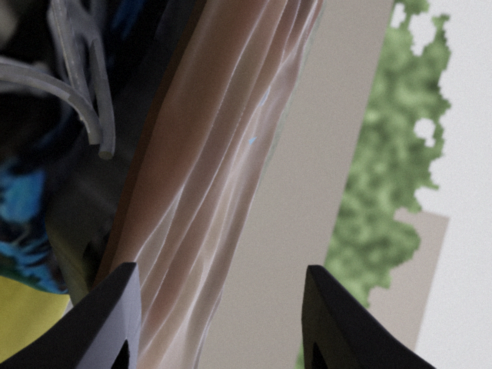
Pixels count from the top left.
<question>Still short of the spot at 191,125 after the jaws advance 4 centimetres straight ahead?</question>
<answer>yes</answer>
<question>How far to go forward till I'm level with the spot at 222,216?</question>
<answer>about 19.6 centimetres</answer>
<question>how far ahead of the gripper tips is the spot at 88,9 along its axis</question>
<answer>about 11.7 centimetres</answer>
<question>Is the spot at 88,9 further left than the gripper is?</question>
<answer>yes</answer>
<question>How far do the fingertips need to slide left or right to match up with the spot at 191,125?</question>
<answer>left by 1.1 centimetres</answer>
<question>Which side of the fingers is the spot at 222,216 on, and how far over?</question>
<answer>left by 0.6 centimetres</answer>
